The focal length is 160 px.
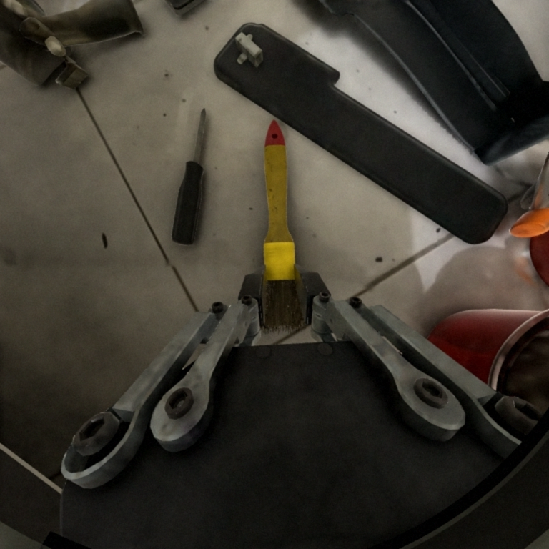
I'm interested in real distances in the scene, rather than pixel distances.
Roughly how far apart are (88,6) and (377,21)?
280mm

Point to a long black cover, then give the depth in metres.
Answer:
(481,211), 0.157 metres

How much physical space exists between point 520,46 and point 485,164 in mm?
89

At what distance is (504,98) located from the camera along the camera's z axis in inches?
6.36

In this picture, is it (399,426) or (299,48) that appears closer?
(399,426)

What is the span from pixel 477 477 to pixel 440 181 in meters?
0.224

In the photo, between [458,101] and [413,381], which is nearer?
[413,381]

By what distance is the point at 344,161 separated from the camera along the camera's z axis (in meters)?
0.167

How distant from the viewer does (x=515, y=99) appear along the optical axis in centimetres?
16.0

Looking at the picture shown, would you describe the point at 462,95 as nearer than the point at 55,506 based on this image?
No

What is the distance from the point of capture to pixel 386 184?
161mm

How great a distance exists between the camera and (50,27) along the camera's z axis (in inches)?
5.92

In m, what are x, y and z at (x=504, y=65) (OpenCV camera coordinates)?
(0.217, -0.197, 0.151)

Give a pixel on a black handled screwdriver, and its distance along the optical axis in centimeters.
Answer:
(190, 215), 14.9 centimeters

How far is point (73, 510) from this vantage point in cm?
2.7

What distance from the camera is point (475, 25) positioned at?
0.147 meters

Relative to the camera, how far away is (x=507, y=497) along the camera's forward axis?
0.008 meters

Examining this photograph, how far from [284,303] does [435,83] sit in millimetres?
268

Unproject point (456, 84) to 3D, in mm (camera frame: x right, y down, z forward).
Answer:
(187, -195, 165)
